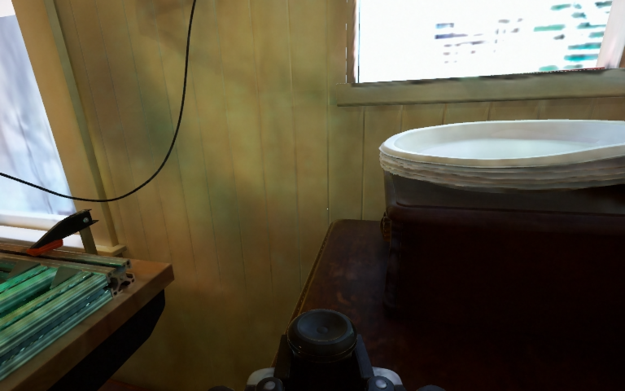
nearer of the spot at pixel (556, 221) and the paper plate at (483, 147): The spot at pixel (556, 221)
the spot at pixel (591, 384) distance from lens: 8.6 inches
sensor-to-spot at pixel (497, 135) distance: 16.0 inches
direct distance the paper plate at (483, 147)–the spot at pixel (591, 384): 10.1 inches
